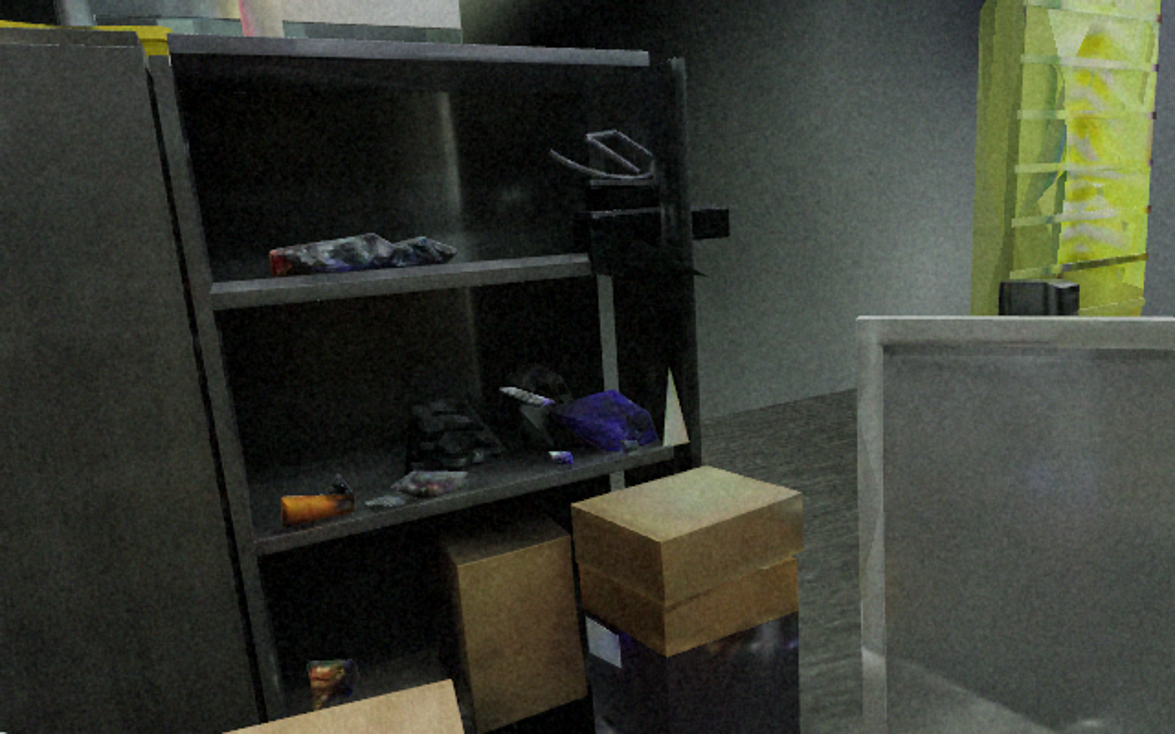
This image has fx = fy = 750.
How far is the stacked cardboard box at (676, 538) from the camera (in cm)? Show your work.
Actual span ≈ 39.0 cm
Edge pixels: (583, 565), (802, 503)
Apparent span = sqrt((802 - 583)^2 + (565 - 503)^2) = 228 px
Depth = focal length * actual span / apparent span = 750 * 39.0 / 228 = 128.3 cm
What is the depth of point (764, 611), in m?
1.26
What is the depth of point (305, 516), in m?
1.17
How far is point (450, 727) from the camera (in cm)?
87.6
